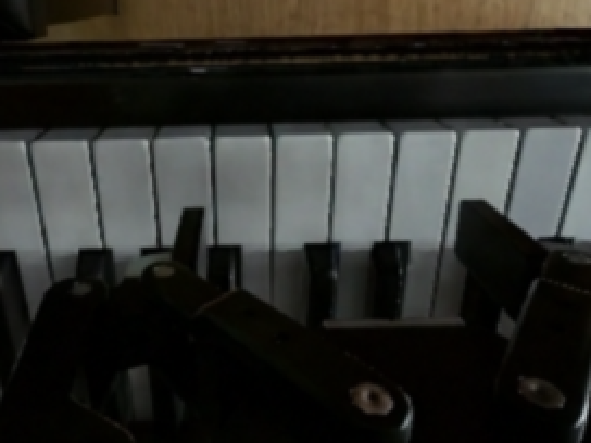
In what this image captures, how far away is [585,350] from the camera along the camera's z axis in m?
0.091

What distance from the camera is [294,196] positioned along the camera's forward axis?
0.190 m

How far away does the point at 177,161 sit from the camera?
0.576 feet

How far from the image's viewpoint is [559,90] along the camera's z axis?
20.4 centimetres

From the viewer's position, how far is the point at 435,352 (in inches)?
3.84

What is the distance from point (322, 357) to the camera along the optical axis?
8.5 cm

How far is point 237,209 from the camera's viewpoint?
19.0 cm

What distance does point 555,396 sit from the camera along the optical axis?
8.1 cm
